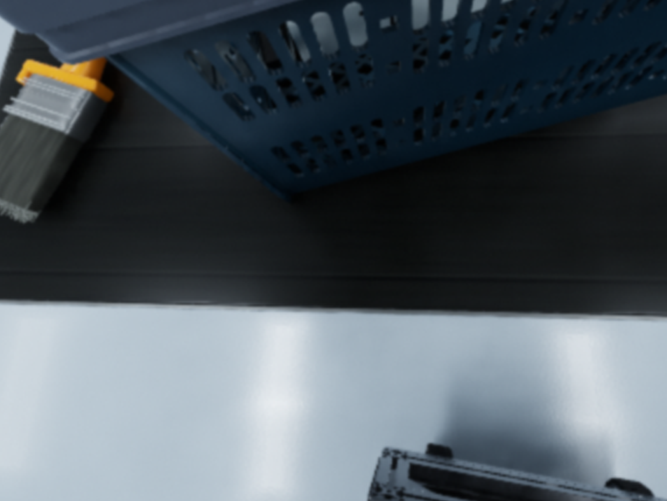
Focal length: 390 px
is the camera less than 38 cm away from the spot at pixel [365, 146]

Yep.

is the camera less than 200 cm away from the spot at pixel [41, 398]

Yep.

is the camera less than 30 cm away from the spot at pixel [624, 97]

Yep.

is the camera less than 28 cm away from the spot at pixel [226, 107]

Yep.

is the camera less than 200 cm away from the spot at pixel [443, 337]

Yep.

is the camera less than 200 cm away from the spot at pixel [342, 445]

Yep.

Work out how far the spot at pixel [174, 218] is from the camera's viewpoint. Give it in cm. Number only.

24.5

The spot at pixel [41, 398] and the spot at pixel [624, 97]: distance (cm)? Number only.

124.4

